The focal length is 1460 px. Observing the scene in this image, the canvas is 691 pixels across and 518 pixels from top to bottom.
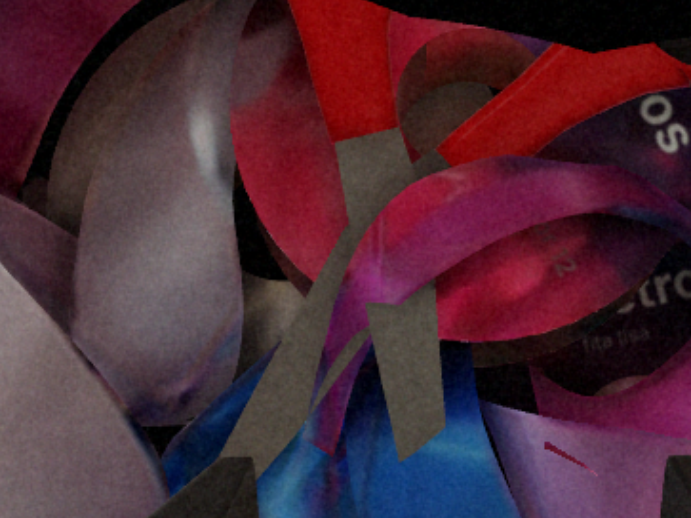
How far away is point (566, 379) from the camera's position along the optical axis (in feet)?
1.10

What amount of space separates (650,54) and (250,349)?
11.4 centimetres

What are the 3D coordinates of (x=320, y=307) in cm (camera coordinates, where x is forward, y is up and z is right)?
(30.5, -1.0, -0.5)

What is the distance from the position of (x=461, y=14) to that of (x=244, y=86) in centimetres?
30.4

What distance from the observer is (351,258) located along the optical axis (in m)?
0.30

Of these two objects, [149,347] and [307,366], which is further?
[149,347]

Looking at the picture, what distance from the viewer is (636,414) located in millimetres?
306

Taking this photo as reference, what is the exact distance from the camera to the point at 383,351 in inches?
11.92

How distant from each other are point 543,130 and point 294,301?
0.08 meters

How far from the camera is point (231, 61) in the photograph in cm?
32.6

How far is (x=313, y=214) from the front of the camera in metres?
0.31

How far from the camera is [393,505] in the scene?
300mm

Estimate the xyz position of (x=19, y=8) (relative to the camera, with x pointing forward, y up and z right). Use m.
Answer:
(0.330, 0.055, -0.072)

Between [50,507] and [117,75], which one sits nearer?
[50,507]

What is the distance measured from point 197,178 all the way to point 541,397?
89 millimetres

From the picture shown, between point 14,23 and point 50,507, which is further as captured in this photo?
point 14,23

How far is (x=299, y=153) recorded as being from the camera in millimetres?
315
